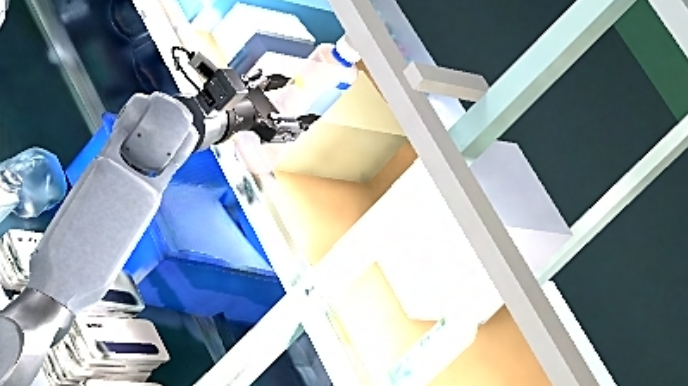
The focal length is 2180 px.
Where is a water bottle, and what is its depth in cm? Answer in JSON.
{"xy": [335, 76], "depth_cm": 283.6}
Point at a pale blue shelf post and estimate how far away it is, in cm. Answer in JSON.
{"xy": [266, 342], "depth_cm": 294.0}
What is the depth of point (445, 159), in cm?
261.3
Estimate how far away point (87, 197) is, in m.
2.589
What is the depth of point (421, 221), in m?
2.994
